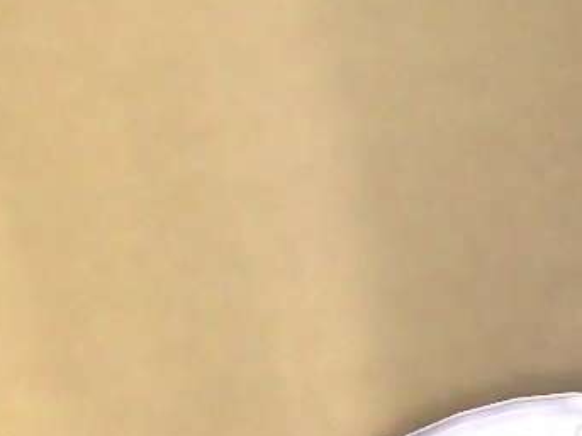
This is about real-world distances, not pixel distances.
Pixel (399, 307) and pixel (38, 36) are 0.049 m apart.
By my estimate, pixel (355, 170) is 0.165 m from the camera.
The estimated depth of pixel (38, 36) from the camera is 0.164 m.
Relative to the camera, pixel (448, 17) sits at a depth of 0.160 m.
Looking through the camera, pixel (394, 352) is about 0.171 m away.
